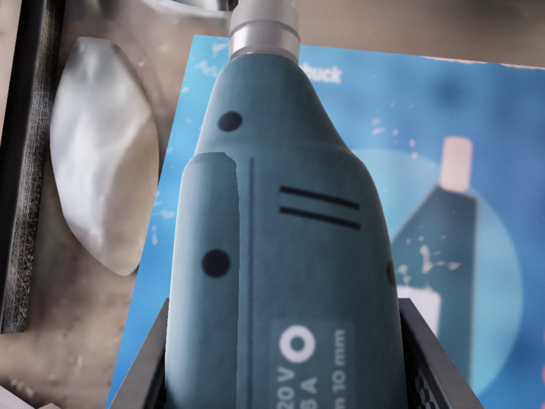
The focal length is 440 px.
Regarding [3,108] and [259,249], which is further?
[3,108]

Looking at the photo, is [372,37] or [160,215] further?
[372,37]

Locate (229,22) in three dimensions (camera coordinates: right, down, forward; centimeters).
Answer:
(-2.7, -11.4, 27.3)

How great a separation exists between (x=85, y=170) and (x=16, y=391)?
11.9cm

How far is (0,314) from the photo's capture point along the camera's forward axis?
0.216 metres

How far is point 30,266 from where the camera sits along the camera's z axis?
235 mm

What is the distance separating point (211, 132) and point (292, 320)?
54 millimetres

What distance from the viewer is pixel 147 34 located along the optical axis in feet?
0.887

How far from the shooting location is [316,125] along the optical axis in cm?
11.7

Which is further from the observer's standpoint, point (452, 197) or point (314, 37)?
point (314, 37)

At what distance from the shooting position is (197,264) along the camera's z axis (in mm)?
101

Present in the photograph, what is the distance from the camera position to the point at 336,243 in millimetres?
103

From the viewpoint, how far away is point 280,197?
10.3 centimetres

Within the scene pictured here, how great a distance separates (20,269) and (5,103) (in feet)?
0.335

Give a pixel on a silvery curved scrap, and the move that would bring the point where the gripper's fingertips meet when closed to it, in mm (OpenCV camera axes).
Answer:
(98, 167), offset (-98, -57, 98)

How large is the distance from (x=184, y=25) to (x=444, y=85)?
0.162 m

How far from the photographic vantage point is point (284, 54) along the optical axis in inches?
5.20

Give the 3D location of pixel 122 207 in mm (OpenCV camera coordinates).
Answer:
(-81, 2, 236)
